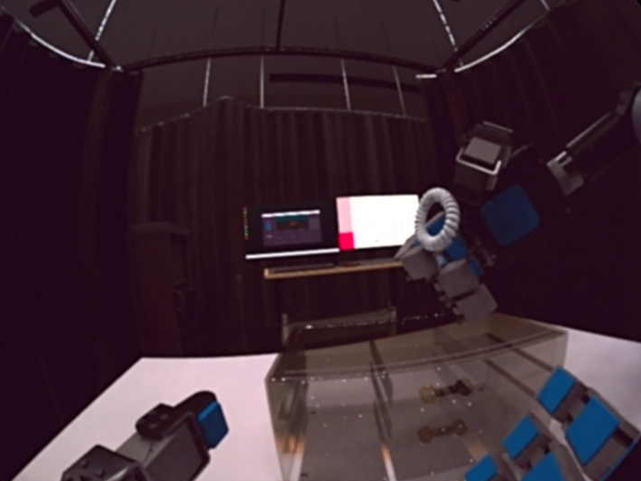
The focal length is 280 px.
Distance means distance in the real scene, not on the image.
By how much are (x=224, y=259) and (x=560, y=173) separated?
1827 millimetres

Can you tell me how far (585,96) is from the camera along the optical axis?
2.578ft

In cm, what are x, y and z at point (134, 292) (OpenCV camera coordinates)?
(-103.2, 28.1, 128.0)

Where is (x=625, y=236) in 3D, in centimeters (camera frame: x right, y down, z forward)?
(131.5, -2.9, 67.1)

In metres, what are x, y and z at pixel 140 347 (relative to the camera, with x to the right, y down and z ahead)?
(-0.982, 0.579, 1.214)

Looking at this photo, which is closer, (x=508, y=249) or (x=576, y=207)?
(x=508, y=249)

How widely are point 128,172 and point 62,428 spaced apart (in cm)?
137.8

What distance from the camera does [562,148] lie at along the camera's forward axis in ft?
3.33

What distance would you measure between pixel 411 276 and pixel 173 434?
0.22m

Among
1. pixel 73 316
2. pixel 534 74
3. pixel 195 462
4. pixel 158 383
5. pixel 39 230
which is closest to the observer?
pixel 195 462

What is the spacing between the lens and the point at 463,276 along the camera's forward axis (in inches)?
8.37

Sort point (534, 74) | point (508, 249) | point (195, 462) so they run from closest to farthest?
point (195, 462) < point (508, 249) < point (534, 74)

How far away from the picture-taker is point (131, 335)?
1222 mm

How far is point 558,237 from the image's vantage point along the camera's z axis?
111.0cm

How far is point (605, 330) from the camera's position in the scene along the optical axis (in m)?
0.74

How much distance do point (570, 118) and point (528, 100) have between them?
323 mm

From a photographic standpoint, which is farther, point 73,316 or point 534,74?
point 534,74

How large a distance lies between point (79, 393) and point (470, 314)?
1780mm

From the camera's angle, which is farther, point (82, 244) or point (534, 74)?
point (534, 74)

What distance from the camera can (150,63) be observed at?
1.12 m

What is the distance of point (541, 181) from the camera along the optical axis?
0.22 meters

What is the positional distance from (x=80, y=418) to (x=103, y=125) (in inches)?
55.81

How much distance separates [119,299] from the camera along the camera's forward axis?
1213 millimetres
